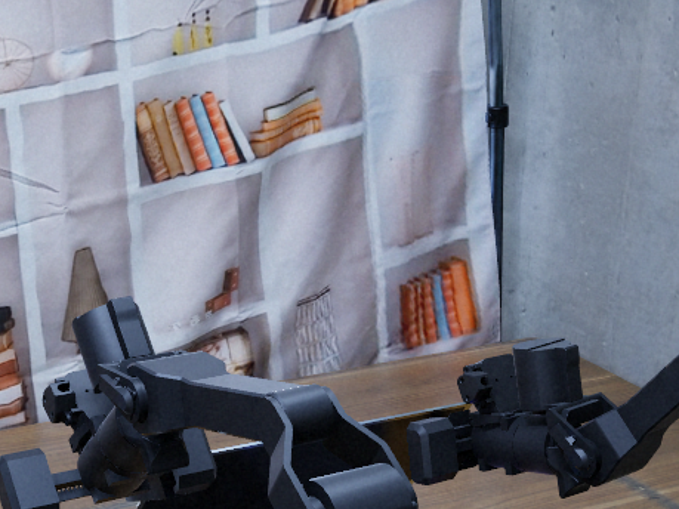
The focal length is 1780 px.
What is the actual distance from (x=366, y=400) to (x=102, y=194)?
1.494 ft

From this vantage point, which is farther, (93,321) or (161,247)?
(161,247)

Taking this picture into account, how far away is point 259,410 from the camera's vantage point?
4.012ft

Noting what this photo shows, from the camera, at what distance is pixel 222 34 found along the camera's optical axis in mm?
2282

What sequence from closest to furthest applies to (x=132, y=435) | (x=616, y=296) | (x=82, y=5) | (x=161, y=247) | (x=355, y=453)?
(x=355, y=453)
(x=132, y=435)
(x=82, y=5)
(x=161, y=247)
(x=616, y=296)

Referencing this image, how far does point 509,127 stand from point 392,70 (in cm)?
30.3

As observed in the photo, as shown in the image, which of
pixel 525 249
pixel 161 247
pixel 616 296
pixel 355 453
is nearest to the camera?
pixel 355 453

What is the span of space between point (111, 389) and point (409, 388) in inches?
43.44

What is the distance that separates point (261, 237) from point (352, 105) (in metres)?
0.22

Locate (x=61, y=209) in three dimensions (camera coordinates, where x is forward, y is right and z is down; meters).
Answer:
(2.210, -0.344, -0.056)

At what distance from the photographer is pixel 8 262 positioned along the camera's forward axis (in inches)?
86.19

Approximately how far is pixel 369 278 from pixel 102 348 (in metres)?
1.10

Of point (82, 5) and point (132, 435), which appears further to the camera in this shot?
point (82, 5)

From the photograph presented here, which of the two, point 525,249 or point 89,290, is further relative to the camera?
point 525,249

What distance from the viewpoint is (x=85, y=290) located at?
226.2 cm

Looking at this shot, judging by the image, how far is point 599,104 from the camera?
2498 mm

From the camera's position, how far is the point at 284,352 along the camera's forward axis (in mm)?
2455

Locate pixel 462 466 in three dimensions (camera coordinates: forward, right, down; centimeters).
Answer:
(180.6, 12.5, 21.6)

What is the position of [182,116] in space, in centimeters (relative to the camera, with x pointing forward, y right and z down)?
(228.2, -20.0, -17.7)

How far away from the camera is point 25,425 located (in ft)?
7.42

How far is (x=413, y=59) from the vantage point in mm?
2471

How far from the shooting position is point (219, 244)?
7.670 feet

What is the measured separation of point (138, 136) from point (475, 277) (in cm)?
60.8
